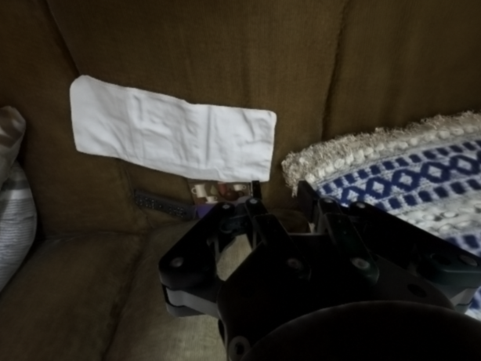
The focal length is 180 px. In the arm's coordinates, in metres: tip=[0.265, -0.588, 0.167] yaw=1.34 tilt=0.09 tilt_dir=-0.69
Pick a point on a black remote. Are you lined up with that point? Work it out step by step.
Black remote: at (158, 205)
Where the gripper would land: (262, 132)
Offset right in the picture ≈ -0.280 m
Offset up in the picture ≈ -0.200 m
Picture right, in the arm's axes = (cos(yaw), sin(yaw)) = (cos(1.34), sin(1.34)) = (0.229, 0.973)
Picture up, in the arm's axes = (-sin(yaw), cos(yaw)) = (-0.973, 0.229)
Move = offset right × picture right + offset up × picture up = -0.280 × (0.229, 0.973) + (-0.200) × (-0.973, 0.229) = (0.130, -0.318) m
Target = tip + move = (0.265, -0.588) + (0.130, -0.318) = (0.395, -0.906) m
Distance to move = √(0.130² + (-0.318)²) = 0.344 m
Lined up (within 0.02 m)? 0.344 ≥ 0.02, so no
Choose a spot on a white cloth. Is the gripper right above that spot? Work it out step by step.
White cloth: at (219, 151)
Where the gripper would land: (262, 132)
Offset right in the picture ≈ -0.098 m
Offset up in the picture ≈ -0.043 m
Picture right, in the arm's axes = (cos(yaw), sin(yaw)) = (cos(1.34), sin(1.34)) = (0.229, 0.973)
Picture up, in the arm's axes = (-sin(yaw), cos(yaw)) = (-0.973, 0.229)
Move = offset right × picture right + offset up × picture up = -0.098 × (0.229, 0.973) + (-0.043) × (-0.973, 0.229) = (0.019, -0.105) m
Target = tip + move = (0.265, -0.588) + (0.019, -0.105) = (0.284, -0.693) m
Distance to move = √(0.019² + (-0.105)²) = 0.107 m
Lined up (within 0.02 m)? 0.107 ≥ 0.02, so no
